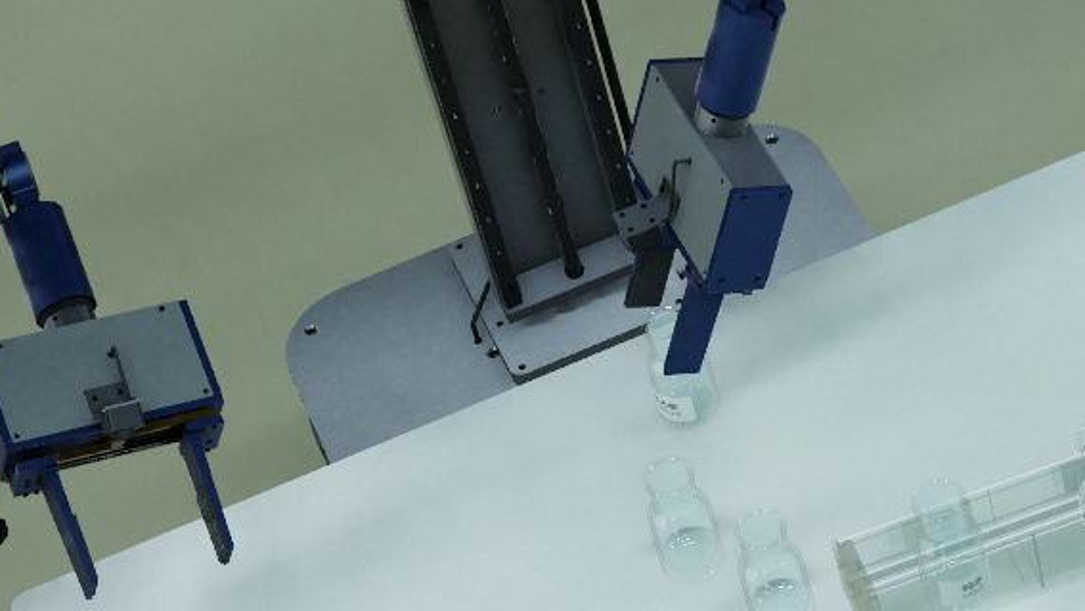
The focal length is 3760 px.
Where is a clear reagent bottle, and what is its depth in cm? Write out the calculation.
Position in the image: (676, 495)
Opposite edges: (650, 529), (713, 511)
Size in pixels = sqrt((713 - 650)^2 + (529 - 511)^2) = 66 px
Real size ≈ 4.4 cm
Depth = focal length * real size / size in pixels = 3760 * 4.4 / 66 = 250.7 cm
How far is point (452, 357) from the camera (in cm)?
329.6
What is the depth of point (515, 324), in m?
3.286
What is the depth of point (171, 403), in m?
2.534
